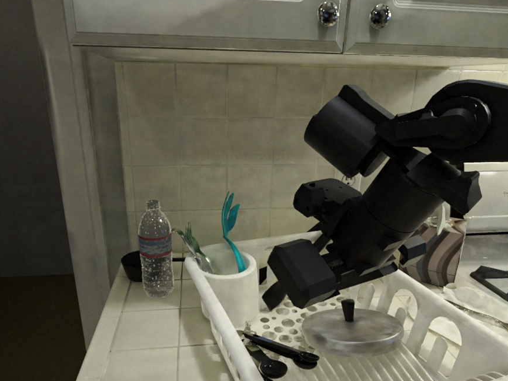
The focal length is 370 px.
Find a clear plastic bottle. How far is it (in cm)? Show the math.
Location: (157, 241)
Edge pixels: (152, 200), (158, 298)
Size in pixels = sqrt((158 - 152)^2 + (298 - 200)^2) = 98 px
Actual size ≈ 19.4 cm
Depth = focal length * actual size / size in pixels = 370 * 19.4 / 98 = 73.2 cm
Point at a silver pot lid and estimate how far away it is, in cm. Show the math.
Location: (341, 338)
Edge pixels: (301, 328), (403, 328)
Size in pixels = 403 - 301 = 102 px
Actual size ≈ 15.0 cm
Depth = focal length * actual size / size in pixels = 370 * 15.0 / 102 = 54.4 cm
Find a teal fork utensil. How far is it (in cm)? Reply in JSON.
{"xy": [226, 224], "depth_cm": 74.1}
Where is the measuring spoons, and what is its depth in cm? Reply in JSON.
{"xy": [270, 368], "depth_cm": 51.4}
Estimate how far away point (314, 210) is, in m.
0.376
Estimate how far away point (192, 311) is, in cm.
70.9
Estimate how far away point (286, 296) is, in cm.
73.8
